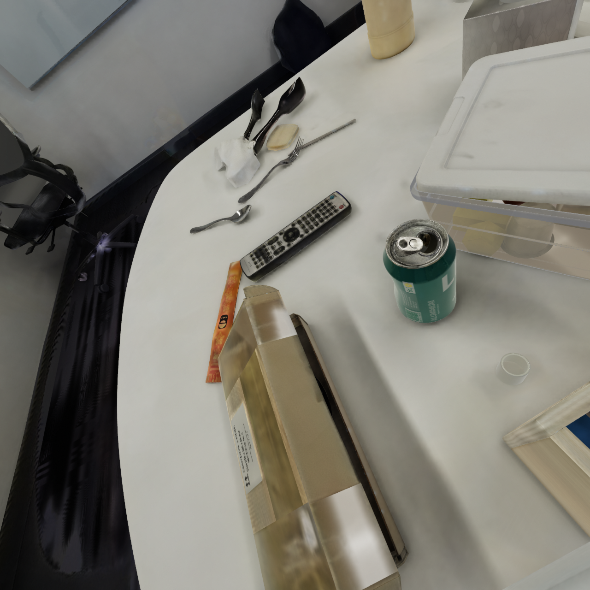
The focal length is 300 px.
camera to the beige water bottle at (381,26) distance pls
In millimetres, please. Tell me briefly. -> The depth of the beige water bottle at (381,26) is 597 millimetres.
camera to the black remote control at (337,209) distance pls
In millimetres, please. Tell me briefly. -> The depth of the black remote control at (337,209) is 472 millimetres.
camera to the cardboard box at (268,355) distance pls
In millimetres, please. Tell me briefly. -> The depth of the cardboard box at (268,355) is 286 millimetres.
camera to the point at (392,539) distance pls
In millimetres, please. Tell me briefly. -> The depth of the point at (392,539) is 243 millimetres.
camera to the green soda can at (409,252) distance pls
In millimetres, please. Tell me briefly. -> The depth of the green soda can at (409,252) is 271 millimetres.
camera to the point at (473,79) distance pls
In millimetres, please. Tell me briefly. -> The depth of the point at (473,79) is 337 millimetres.
